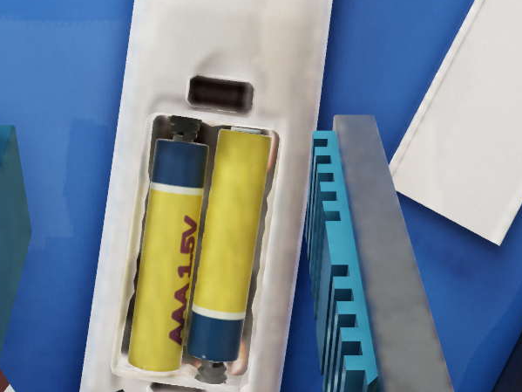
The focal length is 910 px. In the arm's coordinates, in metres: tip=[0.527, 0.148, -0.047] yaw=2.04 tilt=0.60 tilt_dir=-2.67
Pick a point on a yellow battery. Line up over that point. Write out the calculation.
Yellow battery: at (174, 181)
Going straight down, the gripper lands at: (177, 169)
Gap right in the picture ≈ -0.001 m
Gap up in the picture ≈ -0.002 m
Picture right, in the arm's axes = (cos(yaw), sin(yaw)) = (cos(2.04), sin(2.04)) = (-0.452, 0.892)
Picture up, in the arm's axes = (-sin(yaw), cos(yaw)) = (-0.892, -0.452)
Move = gap right × picture right + gap up × picture up = -0.001 × (-0.452, 0.892) + (-0.002) × (-0.892, -0.452) = (0.002, 0.000) m
New position = tip + move = (0.527, 0.148) + (0.002, 0.000) = (0.529, 0.148) m
Length of the move = √(0.002² + 0.000²) = 0.002 m
Lined up before moving (within 0.02 m)? 0.002 < 0.02, so yes
